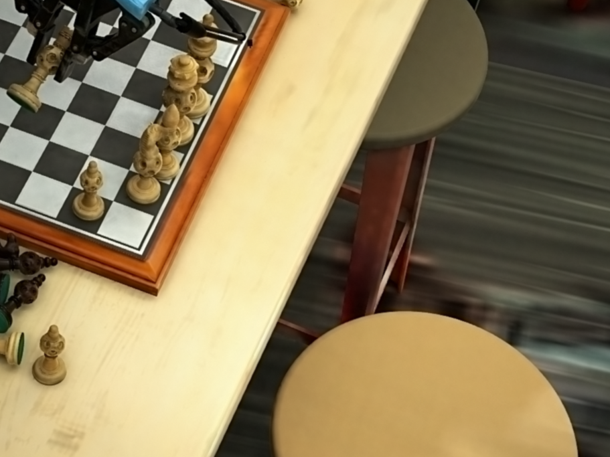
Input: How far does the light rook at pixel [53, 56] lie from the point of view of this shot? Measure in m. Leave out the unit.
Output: 1.69
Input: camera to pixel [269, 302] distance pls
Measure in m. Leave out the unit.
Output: 1.77
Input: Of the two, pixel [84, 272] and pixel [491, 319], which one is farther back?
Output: pixel [491, 319]
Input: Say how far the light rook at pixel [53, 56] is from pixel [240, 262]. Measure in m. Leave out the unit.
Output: 0.26
